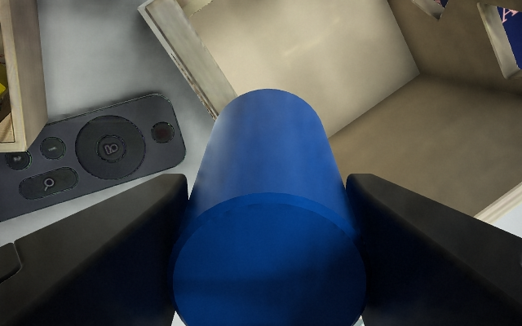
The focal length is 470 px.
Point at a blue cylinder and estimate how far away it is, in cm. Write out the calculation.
Position in the image: (256, 226)
Edge pixels: (185, 207), (351, 207)
Size in pixels = 351 - 185 = 166 px
True size ≈ 2.4 cm
Distance from the camera = focal length × true size / size in pixels = 470 × 2.4 / 166 = 6.8 cm
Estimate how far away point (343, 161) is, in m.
0.272
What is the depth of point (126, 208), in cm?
6.0
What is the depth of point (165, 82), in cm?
27.6
